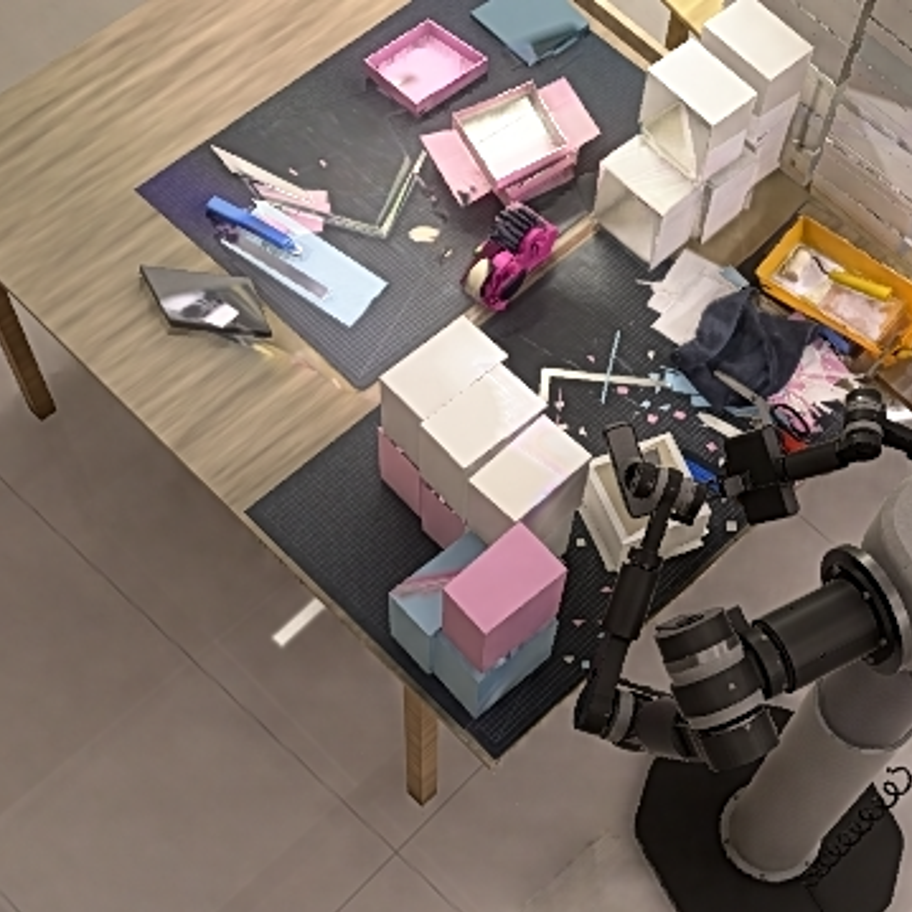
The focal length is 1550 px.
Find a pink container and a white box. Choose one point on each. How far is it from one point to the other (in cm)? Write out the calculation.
Pink container: pixel (519, 143), depth ≈ 287.9 cm
White box: pixel (476, 420), depth ≈ 231.2 cm
Offset in the image plane ≈ 58.7 cm
Depth offset = 287.9 − 231.2 = 56.7 cm
Total distance = √(offset in the image plane² + depth offset²) = √(58.7² + 56.7²) = 81.6 cm
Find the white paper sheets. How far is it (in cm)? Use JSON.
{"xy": [674, 308], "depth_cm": 279.8}
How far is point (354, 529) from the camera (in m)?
2.58
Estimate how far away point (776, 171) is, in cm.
295.5
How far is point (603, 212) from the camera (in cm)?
287.3
